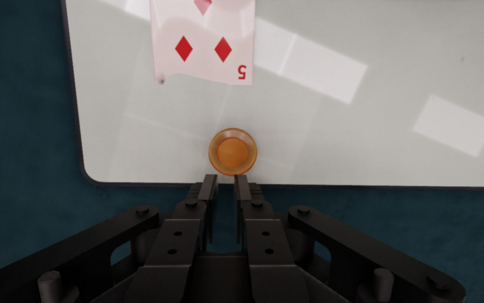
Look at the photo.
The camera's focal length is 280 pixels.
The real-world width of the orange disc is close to 2.9 cm.
